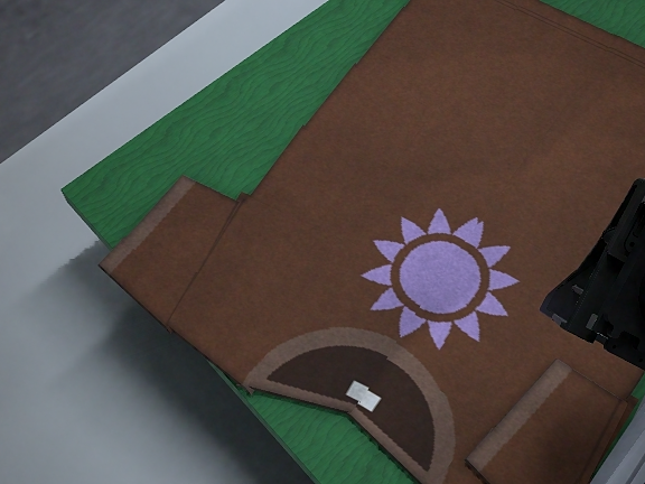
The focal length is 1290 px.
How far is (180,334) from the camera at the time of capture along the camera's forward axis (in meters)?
0.950

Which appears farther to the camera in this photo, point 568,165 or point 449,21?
point 449,21

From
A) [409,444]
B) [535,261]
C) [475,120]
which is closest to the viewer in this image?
[409,444]

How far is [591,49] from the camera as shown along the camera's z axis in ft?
3.420

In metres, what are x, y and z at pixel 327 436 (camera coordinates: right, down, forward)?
(0.004, 0.137, 0.906)

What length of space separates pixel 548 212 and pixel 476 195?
56 millimetres

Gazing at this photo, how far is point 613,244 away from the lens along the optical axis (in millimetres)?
740

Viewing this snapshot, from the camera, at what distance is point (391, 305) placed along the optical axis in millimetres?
946

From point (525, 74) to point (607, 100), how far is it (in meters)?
0.069

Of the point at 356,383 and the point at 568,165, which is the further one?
the point at 568,165

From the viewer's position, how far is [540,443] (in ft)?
2.890

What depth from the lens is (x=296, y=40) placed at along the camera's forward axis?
3.537ft

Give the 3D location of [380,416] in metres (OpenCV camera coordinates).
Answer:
(0.041, 0.122, 0.905)

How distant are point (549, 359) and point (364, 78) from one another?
0.284 meters

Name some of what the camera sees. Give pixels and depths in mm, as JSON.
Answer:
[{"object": "board", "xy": [218, 147], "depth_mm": 1033}]

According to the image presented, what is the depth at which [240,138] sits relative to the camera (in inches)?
40.75

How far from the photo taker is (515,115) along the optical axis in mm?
1018

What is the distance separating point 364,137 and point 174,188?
0.509 feet
